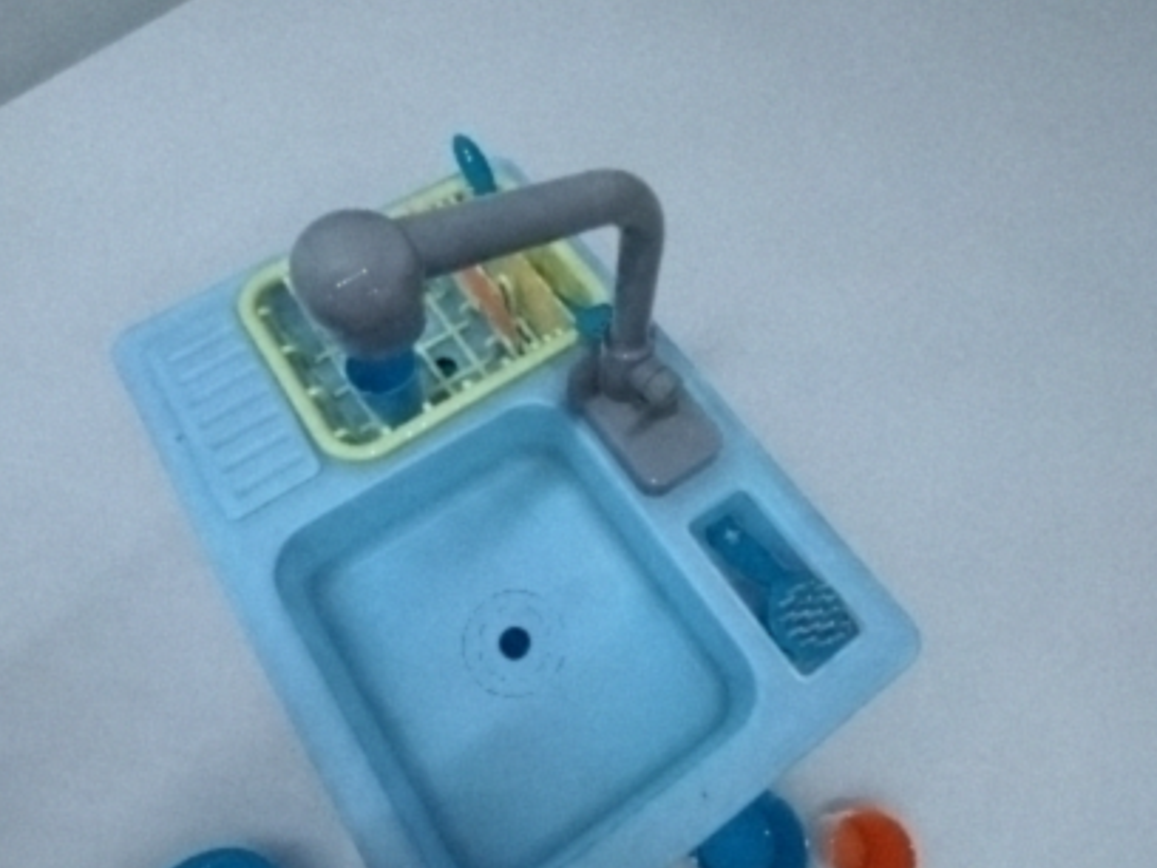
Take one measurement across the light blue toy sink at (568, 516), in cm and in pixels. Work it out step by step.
Actual size ≈ 26.5 cm
Edge pixels: (272, 688), (739, 419)
Size in the image = √((739 - 272)² + (688 - 419)²) = 539 px
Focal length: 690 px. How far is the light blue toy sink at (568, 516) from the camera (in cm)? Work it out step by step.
Depth = focal length × actual size / size in the image = 690 × 26.5 / 539 = 33.9 cm
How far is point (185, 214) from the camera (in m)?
0.548
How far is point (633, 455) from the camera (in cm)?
34.5
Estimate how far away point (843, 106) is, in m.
0.607
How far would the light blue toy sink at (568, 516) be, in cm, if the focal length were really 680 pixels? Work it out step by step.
Depth = focal length × actual size / size in the image = 680 × 26.5 / 539 = 33.4 cm
